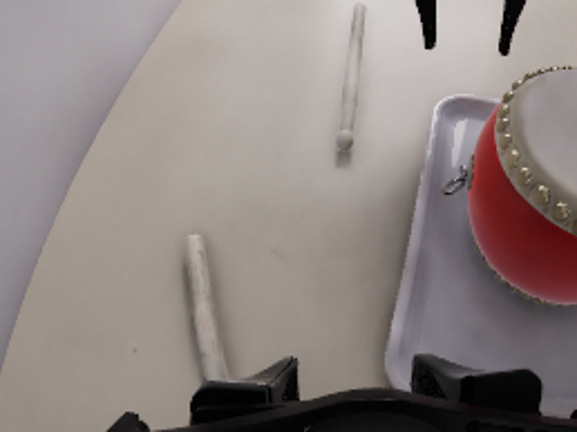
how far to the drumstick near (200, 294) from the fingertips Answer: 12.1 centimeters
Does the point at (276, 307) appear on the left or right relative to the tool tip? Answer: Left
Relative to the gripper's current aim, how far over and up or down is the point at (479, 92)? Answer: 12.7 centimeters right, 18.7 centimeters up
How far apart are the jaw tips and the point at (110, 135)? Answer: 33.1 centimeters
How far above or below the gripper's pointing line is the point at (276, 307) in the wrist camera image? Answer: 1.5 centimeters up
how far do the fingers have to go forward to get to the point at (479, 92) Answer: 17.5 centimeters
